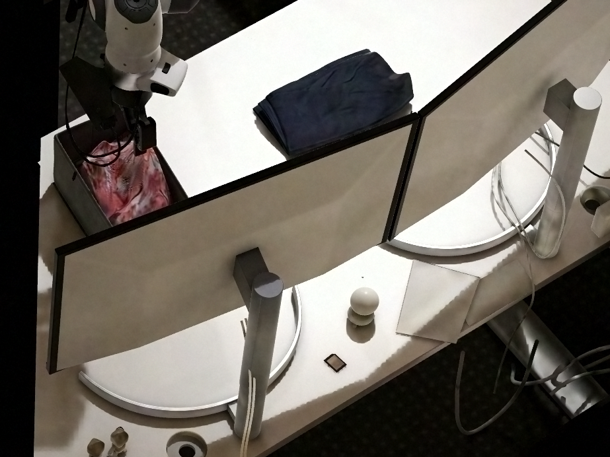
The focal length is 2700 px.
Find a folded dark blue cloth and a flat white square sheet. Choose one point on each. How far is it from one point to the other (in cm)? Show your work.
Folded dark blue cloth: pixel (353, 106), depth ≈ 481.6 cm
Flat white square sheet: pixel (442, 302), depth ≈ 463.1 cm
Difference across the image ≈ 37.5 cm
Depth difference = 481.6 - 463.1 = 18.5 cm
Straight-line distance = √(difference across the image² + depth difference²) = √(37.5² + 18.5²) = 41.8 cm
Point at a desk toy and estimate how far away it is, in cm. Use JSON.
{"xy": [119, 437], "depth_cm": 436.2}
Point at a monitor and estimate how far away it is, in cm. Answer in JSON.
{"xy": [352, 198], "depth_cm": 421.7}
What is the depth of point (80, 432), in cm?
443.8
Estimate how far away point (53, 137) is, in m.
4.763
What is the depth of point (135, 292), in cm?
411.7
